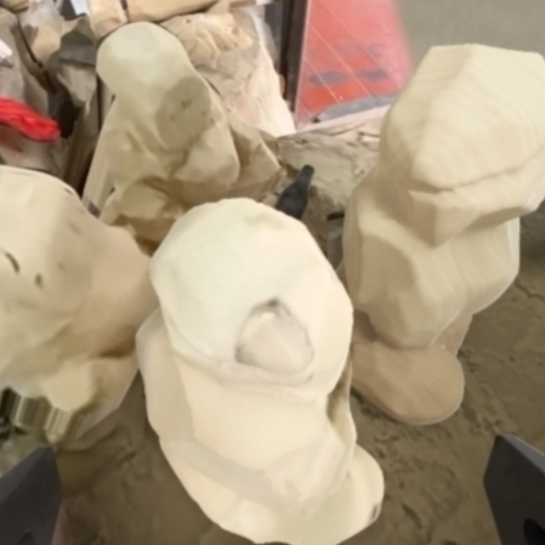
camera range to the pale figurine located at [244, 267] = 5.3 inches
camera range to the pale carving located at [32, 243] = 9.0 inches
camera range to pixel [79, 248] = 9.7 inches
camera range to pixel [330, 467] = 7.3 inches
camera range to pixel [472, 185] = 7.3 inches
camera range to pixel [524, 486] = 3.8 inches
